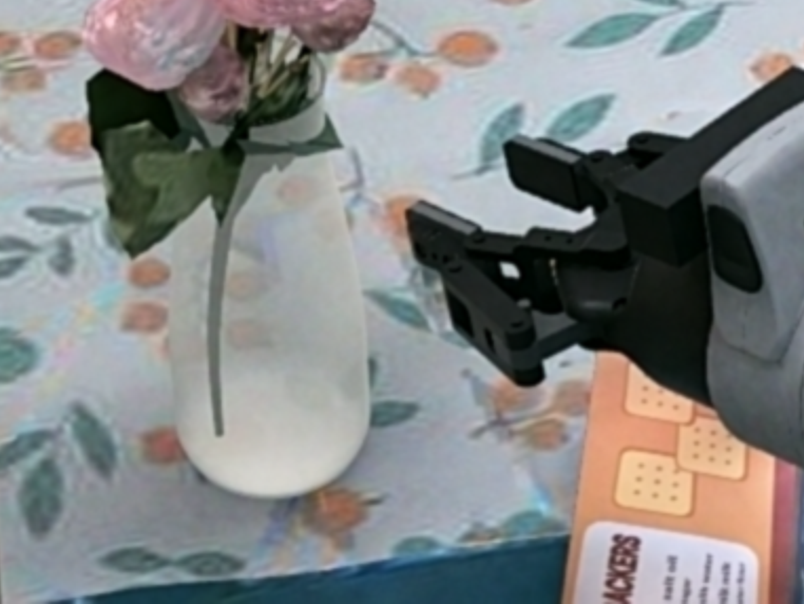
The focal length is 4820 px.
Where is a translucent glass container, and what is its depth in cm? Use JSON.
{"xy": [254, 376], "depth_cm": 193.8}
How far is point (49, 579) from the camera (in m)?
1.95
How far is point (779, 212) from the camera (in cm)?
164.6
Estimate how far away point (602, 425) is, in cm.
194.8
